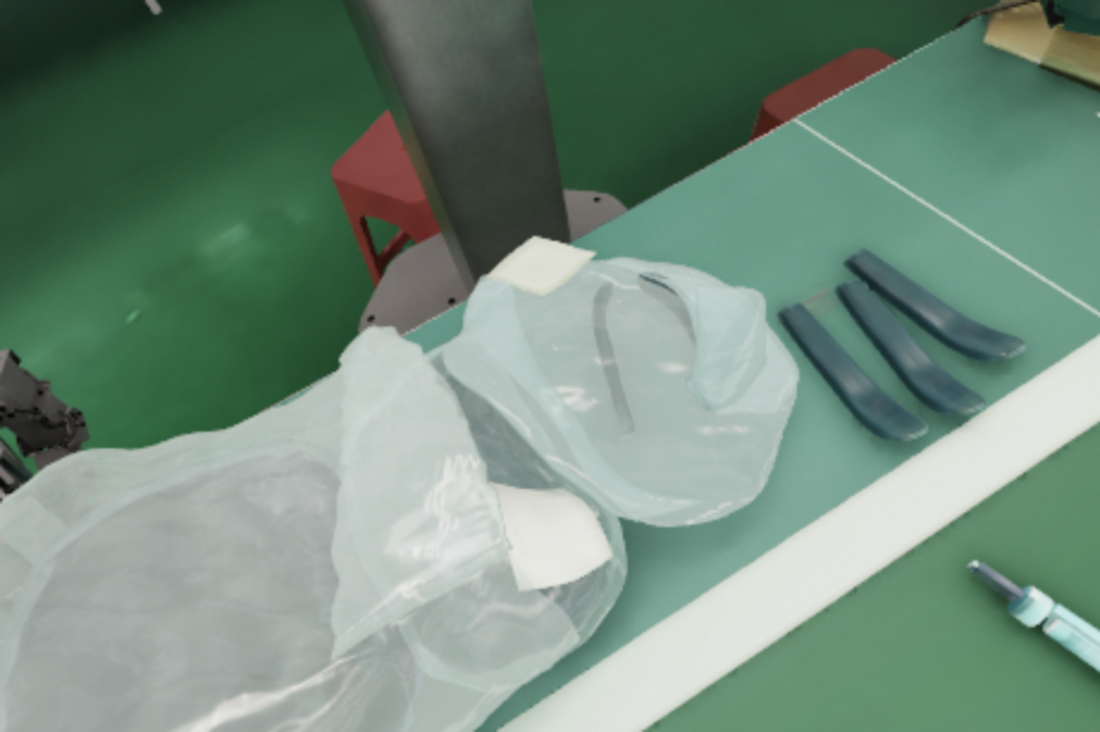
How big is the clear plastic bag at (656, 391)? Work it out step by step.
Real size ≈ 23.0 cm
Edge pixels: (463, 322), (782, 437)
Size in the image = sqrt((782 - 463)^2 + (437 - 322)^2) = 339 px
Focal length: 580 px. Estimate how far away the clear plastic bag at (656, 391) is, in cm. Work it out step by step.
Depth = focal length * real size / size in the image = 580 * 23.0 / 339 = 39.4 cm
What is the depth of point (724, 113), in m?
1.73
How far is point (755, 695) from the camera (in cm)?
33.0
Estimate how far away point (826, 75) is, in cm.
106.4
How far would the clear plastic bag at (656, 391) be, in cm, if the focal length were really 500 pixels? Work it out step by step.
Depth = focal length * real size / size in the image = 500 * 23.0 / 339 = 33.9 cm
